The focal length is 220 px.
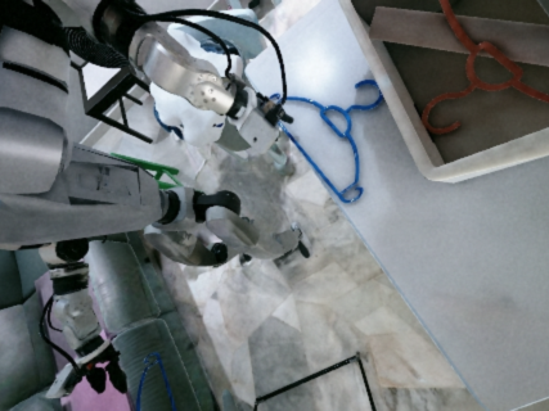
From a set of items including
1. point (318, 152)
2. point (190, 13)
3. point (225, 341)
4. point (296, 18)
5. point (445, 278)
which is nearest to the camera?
point (190, 13)

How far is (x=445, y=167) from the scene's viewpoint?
0.703 ft

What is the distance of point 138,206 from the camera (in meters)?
0.41

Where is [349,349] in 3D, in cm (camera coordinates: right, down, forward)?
(35.1, 68.4, 101.8)

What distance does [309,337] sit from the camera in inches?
42.68

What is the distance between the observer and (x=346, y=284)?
3.480ft

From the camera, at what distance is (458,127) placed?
36.2 cm

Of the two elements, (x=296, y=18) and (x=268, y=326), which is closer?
(x=268, y=326)

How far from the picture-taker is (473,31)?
30.1 centimetres

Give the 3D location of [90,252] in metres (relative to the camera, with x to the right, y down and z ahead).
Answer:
(-0.921, 0.235, 1.078)

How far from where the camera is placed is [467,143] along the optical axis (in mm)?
355

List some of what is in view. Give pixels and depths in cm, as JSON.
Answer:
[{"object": "dark wooden chair", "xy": [111, 86], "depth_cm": 120.0}, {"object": "black drying rack", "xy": [288, 387], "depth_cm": 104.4}]

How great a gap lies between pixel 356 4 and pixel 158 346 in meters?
1.39

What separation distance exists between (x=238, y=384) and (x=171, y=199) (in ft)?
3.84

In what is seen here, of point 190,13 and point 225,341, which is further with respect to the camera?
point 225,341

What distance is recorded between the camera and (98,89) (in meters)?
1.24

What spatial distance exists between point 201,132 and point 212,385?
1361mm

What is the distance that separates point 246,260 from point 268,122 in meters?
1.04
